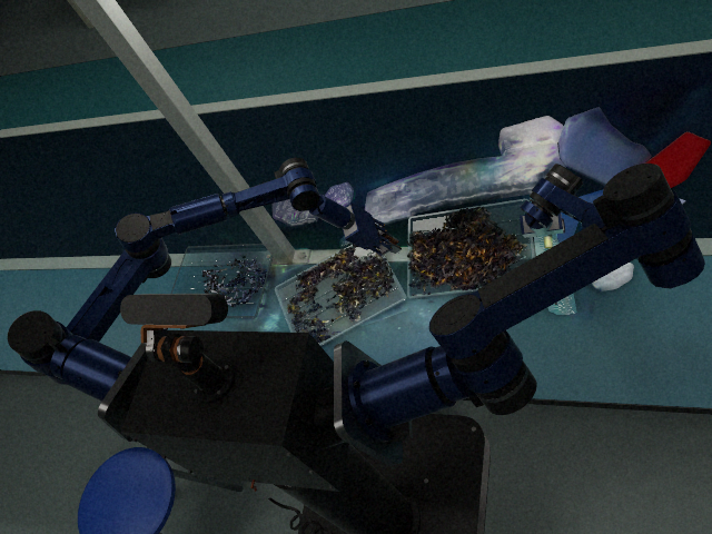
1. Is the light grey post at pixel [134, 48] nearer to the point the photo was taken from than the clear plastic bag at pixel [534, 142]? (yes/no)
Yes
2. How much is the distance from the translucent tray at pixel [324, 287] to the clear plastic bag at pixel [534, 142] in feet? A rough figure will do.
About 2 ft
3. How distant is the red cloth at pixel [681, 157] from the light grey post at pixel [134, 48] in feet? A rough figure will do.
About 4 ft
4. Let me know the depth of the red cloth at pixel [681, 157]. In feet, please. A rough figure will do.
About 5 ft
5. Does the gap between the lens and the translucent tray at pixel [324, 287] exceed 3 ft? (yes/no)
Yes
6. What's the range from the camera to the point at [583, 152] in feet? A rough figure will do.
About 6 ft
7. depth of the point at [594, 51]
In feet, please. A rough figure will do.
About 6 ft
8. Give me the difference in range between the point at [207, 94] and the point at [223, 346], the first being farther. In feet, please. A rough figure will do.
About 4 ft
